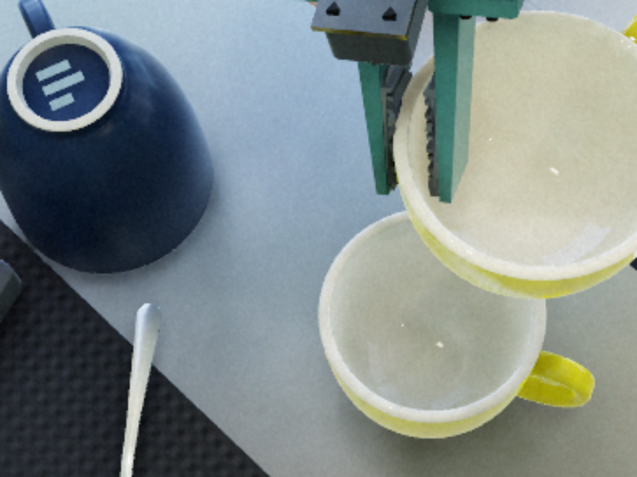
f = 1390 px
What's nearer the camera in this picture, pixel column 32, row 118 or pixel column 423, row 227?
pixel column 423, row 227
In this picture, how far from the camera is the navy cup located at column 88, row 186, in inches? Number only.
23.0
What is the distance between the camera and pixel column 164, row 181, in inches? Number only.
23.8
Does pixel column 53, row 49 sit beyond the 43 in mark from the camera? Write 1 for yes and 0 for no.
0
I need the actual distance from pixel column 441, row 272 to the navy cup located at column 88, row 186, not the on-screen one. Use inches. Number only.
6.1
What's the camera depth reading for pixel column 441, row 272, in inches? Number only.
23.9
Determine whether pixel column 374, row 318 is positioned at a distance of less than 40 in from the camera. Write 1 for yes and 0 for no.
1
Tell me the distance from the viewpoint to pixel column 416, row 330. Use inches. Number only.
24.4
